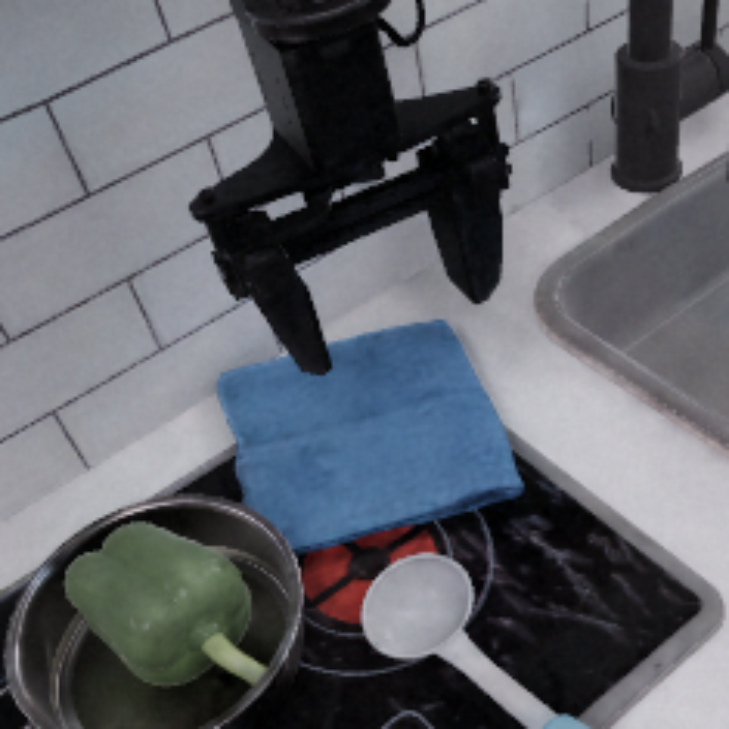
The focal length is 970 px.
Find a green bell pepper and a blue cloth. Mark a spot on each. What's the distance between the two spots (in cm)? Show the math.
Green bell pepper: pixel (153, 609), depth ≈ 30.3 cm
Blue cloth: pixel (370, 473), depth ≈ 38.1 cm
Difference in the image plane ≈ 7.4 cm
Depth difference = 38.1 − 30.3 = 7.8 cm
Straight-line distance = √(difference in the image plane² + depth difference²) = √(7.4² + 7.8²) = 10.8 cm
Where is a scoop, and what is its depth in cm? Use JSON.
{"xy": [392, 615], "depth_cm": 33.7}
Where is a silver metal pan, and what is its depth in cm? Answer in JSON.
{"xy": [69, 708], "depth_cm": 33.3}
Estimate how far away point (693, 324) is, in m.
0.523
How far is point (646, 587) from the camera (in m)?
0.339
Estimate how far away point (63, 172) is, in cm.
34.1
